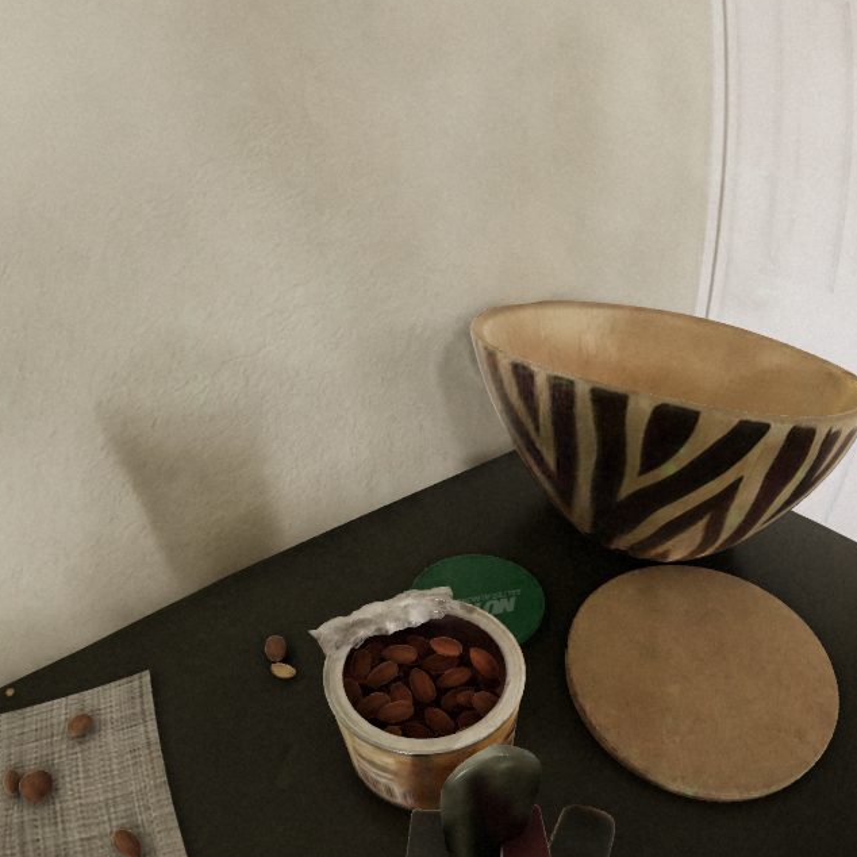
Question: Say whether the round tan board at (663, 649) is left of the gripper. Reply YES or NO.
Answer: NO

Question: Say whether the striped wooden bowl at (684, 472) is left of the gripper. Reply YES or NO.
Answer: NO

Question: Teleop check — nudging the hand 8 centimetres forward, would it still be short of the round tan board at (663, 649)? Reply YES or NO.
Answer: YES

Question: How far must you still advance to be level with the striped wooden bowl (cm)? A rough figure will do.
Answer: 17 centimetres

Question: In the tool frame, what's the up-or-down component of the offset to the striped wooden bowl from the tool axis (cm)? A rough figure will do.
Answer: 5 centimetres up

